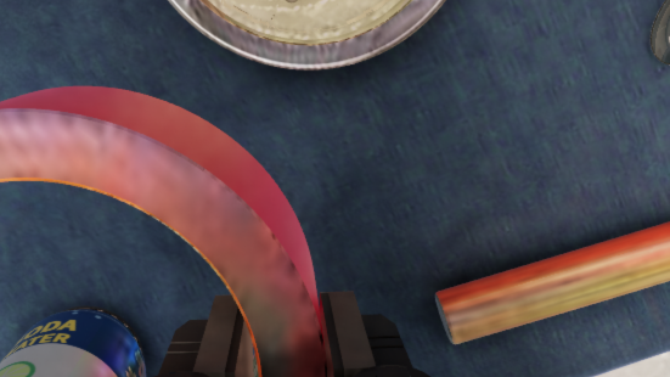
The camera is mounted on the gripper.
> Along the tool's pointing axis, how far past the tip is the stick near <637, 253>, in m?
0.187
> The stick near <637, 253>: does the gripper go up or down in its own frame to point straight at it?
down
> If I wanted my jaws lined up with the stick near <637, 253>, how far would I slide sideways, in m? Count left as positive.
-0.156
